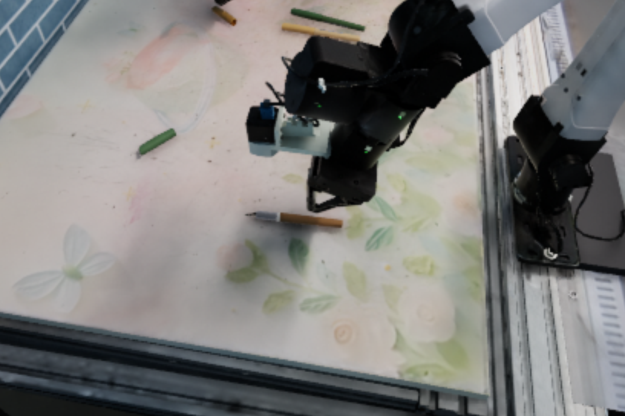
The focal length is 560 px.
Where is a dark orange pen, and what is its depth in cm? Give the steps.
Location: (297, 217)
Opposite edges: (249, 213), (343, 224)
Span in the image = √((343 − 249)² + (224 − 213)²) = 95 px
Real span ≈ 11.9 cm
Depth = focal length × real span / span in the image = 560 × 11.9 / 95 = 70.1 cm
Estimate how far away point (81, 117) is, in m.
0.847
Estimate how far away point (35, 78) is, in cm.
90.8
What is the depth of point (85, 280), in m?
0.666
